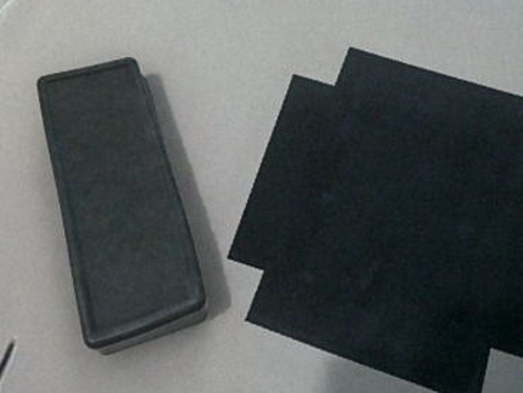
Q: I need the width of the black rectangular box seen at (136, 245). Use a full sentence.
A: The black rectangular box seen at (136, 245) is approximately 5.1 centimetres in width.
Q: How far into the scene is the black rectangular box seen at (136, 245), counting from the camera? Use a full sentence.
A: The image puts the black rectangular box seen at (136, 245) at a depth of 28.1 centimetres.
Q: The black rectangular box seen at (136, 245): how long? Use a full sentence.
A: The maximum extent of the black rectangular box seen at (136, 245) is roughly 12.9 centimetres.
